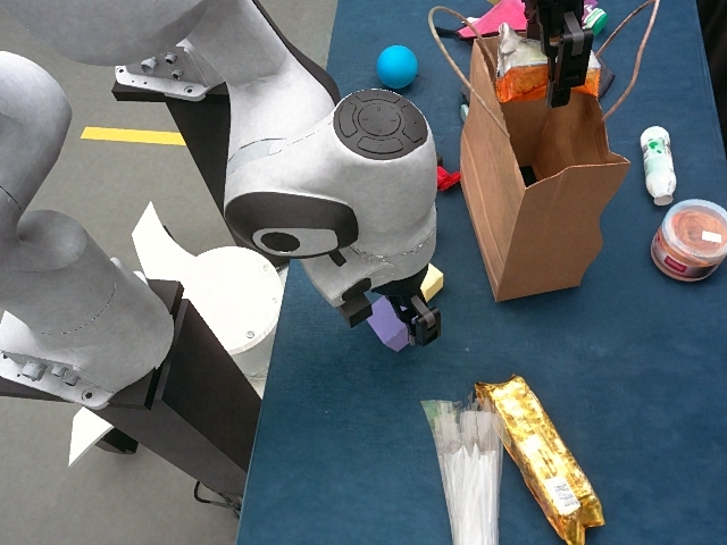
How far is the straws at (479, 463) located from point (663, 429) (cm)? I'd say 22.7 centimetres.
Out of point (663, 429) and point (422, 110), which is closer in? Point (663, 429), I think.
Tell me the distance from the camera to the gold package at (521, 442). (Unit: cm) The camera is 69.7 centimetres from the gold package at (521, 442).
Note to self: check how much farther the white bottle at (659, 167) is from the camera than the brown paper bag at (524, 244). (Unit: cm) by 15.2 centimetres
Are the camera and the straws at (479, 463) less than 200 centimetres apart? Return a boolean. True
In this picture, how far from the camera is the blue ball at (400, 61) (cm)? Looks like 97.2 centimetres.
quick q: point (573, 325) under 200 centimetres from the cam? Return a boolean. True
